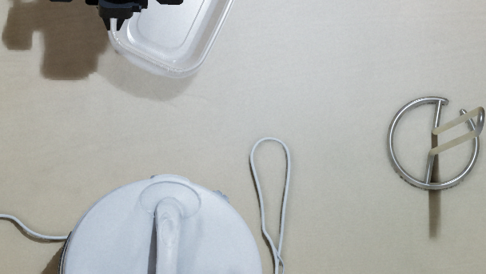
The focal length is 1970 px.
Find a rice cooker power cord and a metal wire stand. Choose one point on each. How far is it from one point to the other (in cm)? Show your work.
Rice cooker power cord: pixel (276, 261), depth ≈ 281.7 cm
Metal wire stand: pixel (470, 121), depth ≈ 286.4 cm
Offset in the image plane ≈ 34.7 cm
Depth offset = 286.4 − 281.7 = 4.7 cm
Total distance = √(offset in the image plane² + depth offset²) = √(34.7² + 4.7²) = 35.0 cm
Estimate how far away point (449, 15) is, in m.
2.898
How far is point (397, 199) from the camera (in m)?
2.851
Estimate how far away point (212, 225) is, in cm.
259.5
